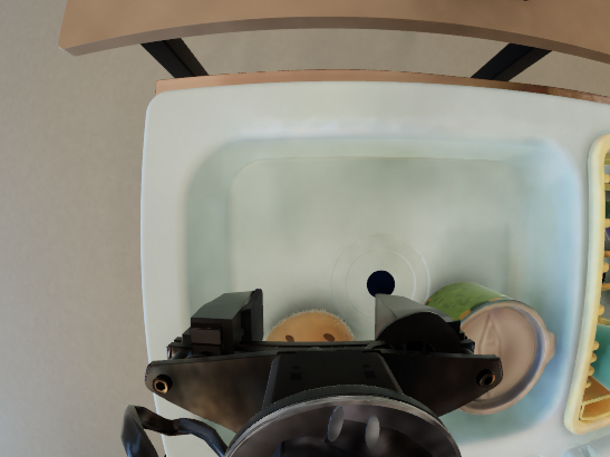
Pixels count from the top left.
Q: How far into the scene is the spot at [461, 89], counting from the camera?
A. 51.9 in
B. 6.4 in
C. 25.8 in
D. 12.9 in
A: B
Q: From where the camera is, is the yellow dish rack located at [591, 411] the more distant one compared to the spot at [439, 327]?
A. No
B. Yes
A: B
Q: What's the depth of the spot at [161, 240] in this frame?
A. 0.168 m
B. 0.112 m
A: A
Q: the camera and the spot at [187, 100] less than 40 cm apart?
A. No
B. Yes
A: B
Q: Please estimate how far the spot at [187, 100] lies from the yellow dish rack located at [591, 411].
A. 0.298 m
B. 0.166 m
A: A
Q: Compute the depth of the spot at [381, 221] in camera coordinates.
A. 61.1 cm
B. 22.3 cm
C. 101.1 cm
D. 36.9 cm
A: B
